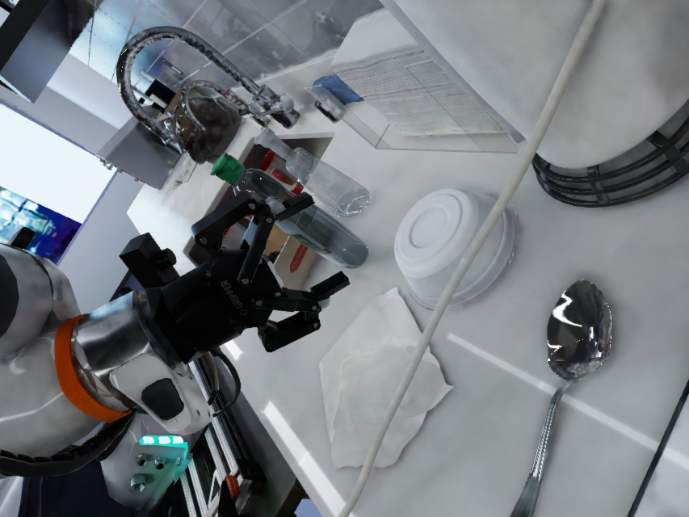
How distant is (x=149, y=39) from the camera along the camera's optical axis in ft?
3.119

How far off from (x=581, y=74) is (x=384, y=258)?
339 millimetres

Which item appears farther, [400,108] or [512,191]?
[400,108]

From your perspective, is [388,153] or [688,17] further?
[388,153]

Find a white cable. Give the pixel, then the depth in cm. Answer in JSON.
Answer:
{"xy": [502, 203], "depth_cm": 30.0}

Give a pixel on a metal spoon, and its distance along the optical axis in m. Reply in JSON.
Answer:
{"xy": [586, 313], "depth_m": 0.335}

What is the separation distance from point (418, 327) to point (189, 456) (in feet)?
1.590

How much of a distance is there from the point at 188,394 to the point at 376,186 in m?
0.432

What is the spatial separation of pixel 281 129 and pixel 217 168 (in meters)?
0.713

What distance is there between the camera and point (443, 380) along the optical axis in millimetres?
416

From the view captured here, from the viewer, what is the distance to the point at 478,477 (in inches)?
13.86

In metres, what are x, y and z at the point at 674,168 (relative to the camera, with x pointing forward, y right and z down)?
(0.334, 0.265, -0.072)

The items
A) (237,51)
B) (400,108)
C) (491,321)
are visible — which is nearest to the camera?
(491,321)

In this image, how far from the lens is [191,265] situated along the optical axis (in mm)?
1216

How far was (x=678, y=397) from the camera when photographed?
0.275 metres

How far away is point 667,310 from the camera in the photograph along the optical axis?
0.302 m

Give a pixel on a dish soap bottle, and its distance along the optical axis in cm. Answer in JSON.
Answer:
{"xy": [343, 245], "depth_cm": 57.5}

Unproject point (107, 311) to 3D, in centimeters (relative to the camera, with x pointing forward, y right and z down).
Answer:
(36.6, -19.1, 4.3)

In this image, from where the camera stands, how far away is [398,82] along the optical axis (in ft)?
1.757

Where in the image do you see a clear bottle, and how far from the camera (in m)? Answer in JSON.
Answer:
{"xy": [338, 187], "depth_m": 0.640}

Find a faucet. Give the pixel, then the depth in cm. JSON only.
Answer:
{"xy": [157, 35], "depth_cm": 95.2}

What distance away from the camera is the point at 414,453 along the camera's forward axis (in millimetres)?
409
